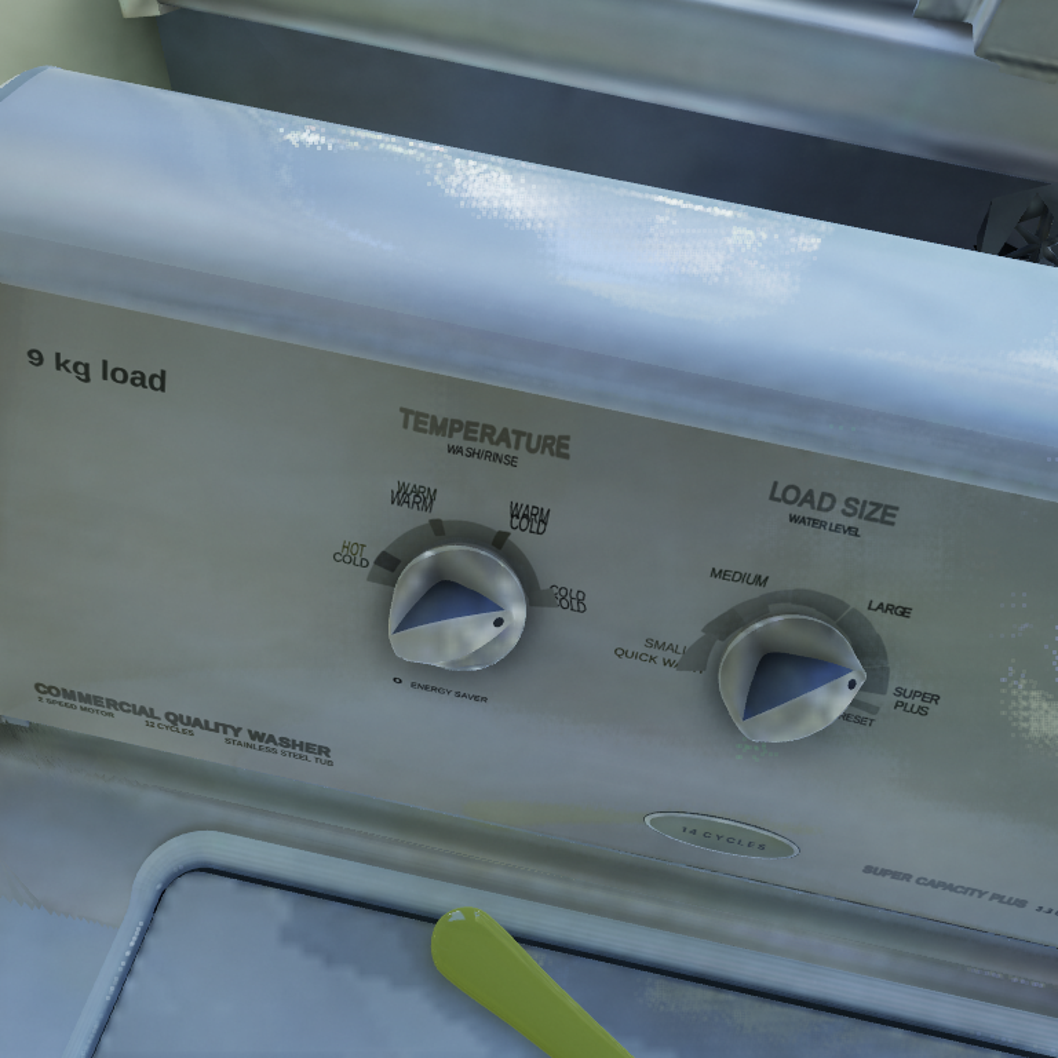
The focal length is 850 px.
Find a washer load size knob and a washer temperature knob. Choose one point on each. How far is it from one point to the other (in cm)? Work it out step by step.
Washer load size knob: at (785, 686), depth ≈ 22.5 cm
Washer temperature knob: at (469, 613), depth ≈ 22.3 cm
Gap across the image ≈ 8.6 cm
Depth gap = 22.5 - 22.3 = 0.2 cm
Total distance = √(gap across the image² + depth gap²) = √(8.6² + 0.2²) = 8.6 cm
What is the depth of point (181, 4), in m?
0.392
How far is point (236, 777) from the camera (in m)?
0.292
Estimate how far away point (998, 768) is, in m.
0.248
